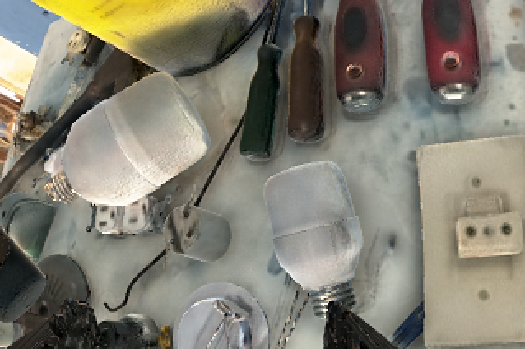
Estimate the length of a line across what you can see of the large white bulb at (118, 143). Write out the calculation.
Physical span ≈ 7.5 cm
Opposite edges: (94, 107), (151, 192)
Span in the image = √((151 - 94)² + (192 - 107)²) = 102 px
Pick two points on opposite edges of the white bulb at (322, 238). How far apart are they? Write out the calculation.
Physical span ≈ 4.6 cm
Opposite edges: (276, 252), (360, 228)
Span in the image = √((360 - 276)² + (252 - 228)²) = 87 px
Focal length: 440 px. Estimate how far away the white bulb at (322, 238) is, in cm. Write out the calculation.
Depth = focal length · physical span / span in the image = 440 · 4.6 / 87 = 23.3 cm
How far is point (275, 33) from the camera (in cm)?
32.2
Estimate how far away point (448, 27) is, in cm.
22.4
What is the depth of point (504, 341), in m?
0.171
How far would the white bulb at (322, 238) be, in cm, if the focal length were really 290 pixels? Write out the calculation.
Depth = focal length · physical span / span in the image = 290 · 4.6 / 87 = 15.3 cm
